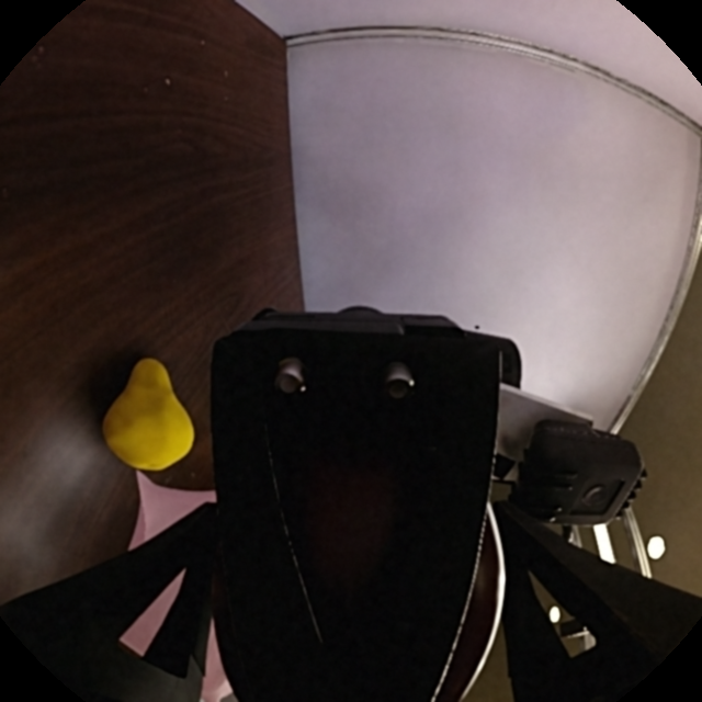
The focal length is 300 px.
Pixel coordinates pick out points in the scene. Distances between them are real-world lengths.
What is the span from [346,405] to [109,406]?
21.9cm

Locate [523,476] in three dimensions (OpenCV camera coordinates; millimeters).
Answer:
(58, 42, 84)

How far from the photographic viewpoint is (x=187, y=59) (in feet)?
0.546

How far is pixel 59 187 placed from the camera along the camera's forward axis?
0.107m

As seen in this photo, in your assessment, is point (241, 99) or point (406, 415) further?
point (241, 99)

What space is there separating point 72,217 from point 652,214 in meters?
0.968

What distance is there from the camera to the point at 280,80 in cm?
35.8

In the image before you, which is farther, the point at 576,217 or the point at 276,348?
the point at 576,217

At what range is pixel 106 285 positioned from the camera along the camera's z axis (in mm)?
168

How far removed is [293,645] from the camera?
0.89 inches

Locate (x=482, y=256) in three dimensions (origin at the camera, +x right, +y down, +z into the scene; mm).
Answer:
(277, -200, 578)

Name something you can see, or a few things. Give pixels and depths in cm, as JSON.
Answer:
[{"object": "yellow pear", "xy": [150, 408], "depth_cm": 16.4}]

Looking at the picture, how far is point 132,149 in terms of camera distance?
0.157 meters

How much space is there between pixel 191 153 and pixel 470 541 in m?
0.343

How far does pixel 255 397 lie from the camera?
5.5cm

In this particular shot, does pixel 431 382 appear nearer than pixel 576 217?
Yes

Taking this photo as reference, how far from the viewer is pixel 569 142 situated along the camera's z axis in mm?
395
